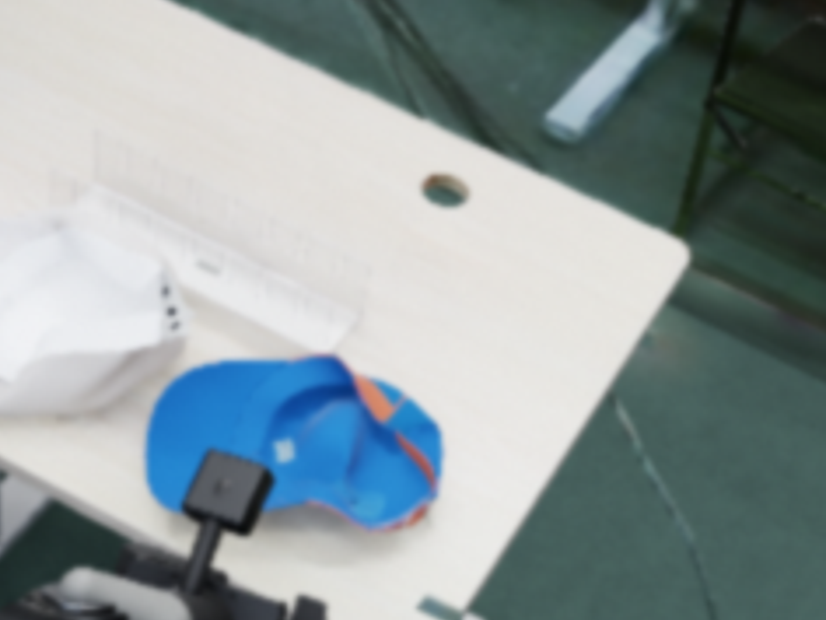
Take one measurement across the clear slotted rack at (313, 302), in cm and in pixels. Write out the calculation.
Real size ≈ 30.2 cm
Edges: (56, 164), (359, 316)
Size in pixels = sqrt((359 - 56)^2 + (316 - 164)^2) = 339 px
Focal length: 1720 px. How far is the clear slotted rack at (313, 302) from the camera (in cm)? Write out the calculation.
Depth = focal length * real size / size in pixels = 1720 * 30.2 / 339 = 153.2 cm
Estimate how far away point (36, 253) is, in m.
1.51
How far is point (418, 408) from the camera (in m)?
1.51
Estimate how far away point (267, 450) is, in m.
1.45
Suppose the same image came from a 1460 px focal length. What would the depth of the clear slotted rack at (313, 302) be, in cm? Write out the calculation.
Depth = focal length * real size / size in pixels = 1460 * 30.2 / 339 = 130.1 cm
